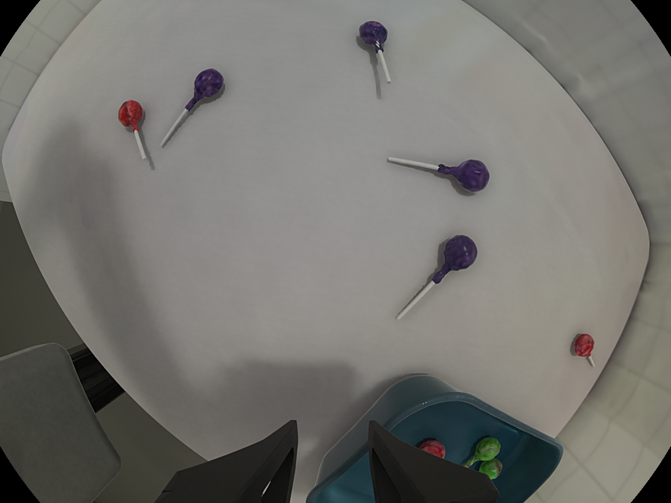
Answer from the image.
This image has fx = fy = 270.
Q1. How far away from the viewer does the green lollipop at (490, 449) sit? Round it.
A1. 18 cm

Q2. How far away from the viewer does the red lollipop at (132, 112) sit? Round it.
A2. 17 cm

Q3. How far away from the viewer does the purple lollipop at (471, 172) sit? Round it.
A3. 18 cm

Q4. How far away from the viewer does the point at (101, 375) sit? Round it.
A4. 28 cm

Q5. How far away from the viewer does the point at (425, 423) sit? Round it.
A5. 20 cm

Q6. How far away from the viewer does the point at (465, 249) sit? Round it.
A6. 18 cm

